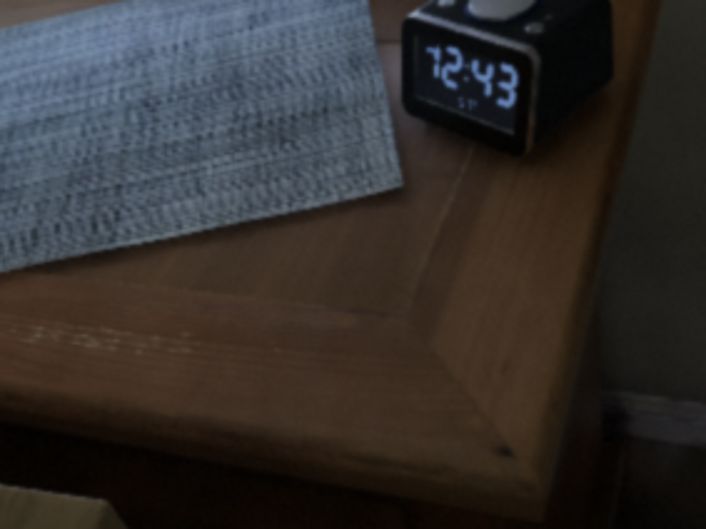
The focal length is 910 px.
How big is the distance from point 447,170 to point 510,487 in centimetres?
21.6

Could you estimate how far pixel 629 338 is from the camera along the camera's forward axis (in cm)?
100.7

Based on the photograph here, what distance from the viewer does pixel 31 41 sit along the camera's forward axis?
2.508 ft

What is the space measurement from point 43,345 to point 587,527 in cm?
62.5

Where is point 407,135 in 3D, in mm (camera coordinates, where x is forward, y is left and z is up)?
(565, -34, 79)

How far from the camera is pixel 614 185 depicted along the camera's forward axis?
50.1 cm

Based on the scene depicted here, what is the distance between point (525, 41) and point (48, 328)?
0.303 metres

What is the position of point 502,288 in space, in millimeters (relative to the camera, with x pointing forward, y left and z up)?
(451, -75, -12)

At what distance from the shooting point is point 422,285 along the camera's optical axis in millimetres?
464

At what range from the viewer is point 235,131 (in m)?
0.605

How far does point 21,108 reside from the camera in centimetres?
68.8

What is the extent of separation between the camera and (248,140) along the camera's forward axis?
23.36 inches

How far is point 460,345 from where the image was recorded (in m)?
0.429

